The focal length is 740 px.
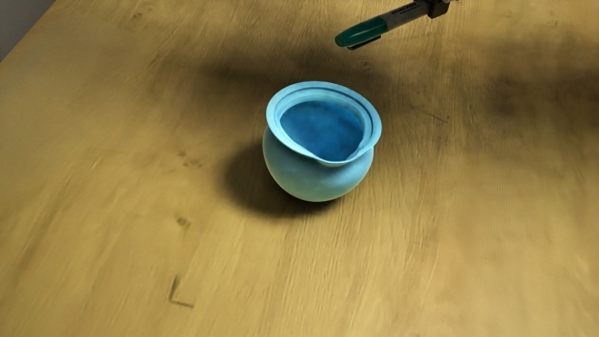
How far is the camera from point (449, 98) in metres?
0.807

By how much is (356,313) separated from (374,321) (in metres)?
0.015

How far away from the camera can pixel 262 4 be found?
0.883 m

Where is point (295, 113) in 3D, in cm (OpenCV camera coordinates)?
(-0.3, -5.2, 69.3)

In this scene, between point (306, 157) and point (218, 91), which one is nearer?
point (306, 157)

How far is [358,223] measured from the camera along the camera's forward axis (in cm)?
66.1

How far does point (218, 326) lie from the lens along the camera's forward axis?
568 millimetres

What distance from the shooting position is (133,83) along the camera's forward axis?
75.1 centimetres

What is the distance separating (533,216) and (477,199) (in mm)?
55

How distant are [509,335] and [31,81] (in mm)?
508

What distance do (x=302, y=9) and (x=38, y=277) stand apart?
0.466m

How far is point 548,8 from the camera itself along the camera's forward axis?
971mm

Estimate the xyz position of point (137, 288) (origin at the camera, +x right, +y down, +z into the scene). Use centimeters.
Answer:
(-12.8, 9.4, 58.2)

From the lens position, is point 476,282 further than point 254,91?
No

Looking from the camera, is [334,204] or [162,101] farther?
[162,101]

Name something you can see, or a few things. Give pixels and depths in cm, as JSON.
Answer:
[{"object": "marker", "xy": [417, 10], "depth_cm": 72.7}, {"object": "small blue pot", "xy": [318, 135], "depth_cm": 70.8}]

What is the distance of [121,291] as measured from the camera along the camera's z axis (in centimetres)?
57.7

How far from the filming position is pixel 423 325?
0.595 metres
